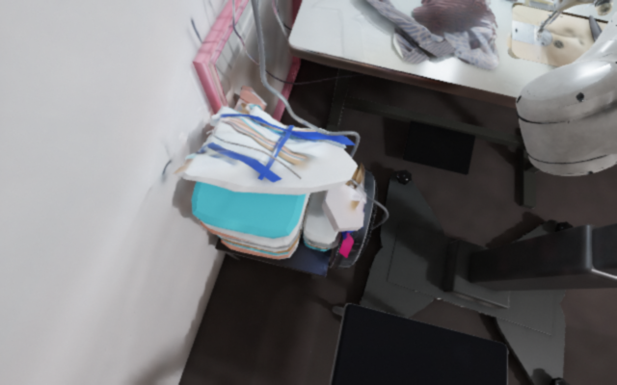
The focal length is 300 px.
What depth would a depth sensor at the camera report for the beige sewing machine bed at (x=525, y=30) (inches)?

28.6 inches

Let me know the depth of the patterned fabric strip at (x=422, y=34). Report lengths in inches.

26.8 inches

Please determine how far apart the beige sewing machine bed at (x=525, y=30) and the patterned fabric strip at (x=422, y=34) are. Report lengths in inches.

10.8 inches

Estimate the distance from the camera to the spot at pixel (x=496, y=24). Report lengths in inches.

27.4 inches

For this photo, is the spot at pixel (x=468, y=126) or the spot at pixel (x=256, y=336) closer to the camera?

the spot at pixel (x=256, y=336)

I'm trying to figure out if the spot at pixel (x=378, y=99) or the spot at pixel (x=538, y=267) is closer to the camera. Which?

the spot at pixel (x=538, y=267)

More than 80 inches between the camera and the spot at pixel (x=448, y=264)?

no

